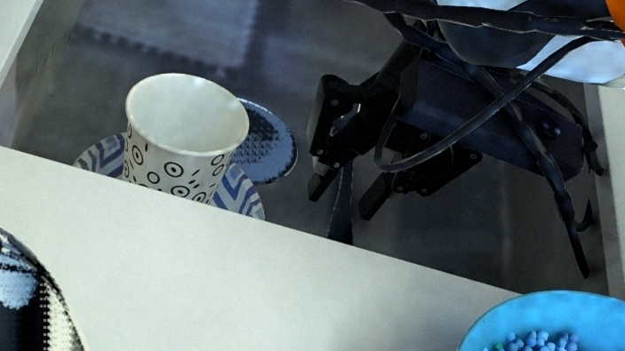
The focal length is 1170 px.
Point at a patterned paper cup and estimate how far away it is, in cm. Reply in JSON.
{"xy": [181, 160], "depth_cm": 80.1}
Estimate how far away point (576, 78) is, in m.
0.690
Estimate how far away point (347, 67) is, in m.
1.107
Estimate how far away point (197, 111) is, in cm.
86.6
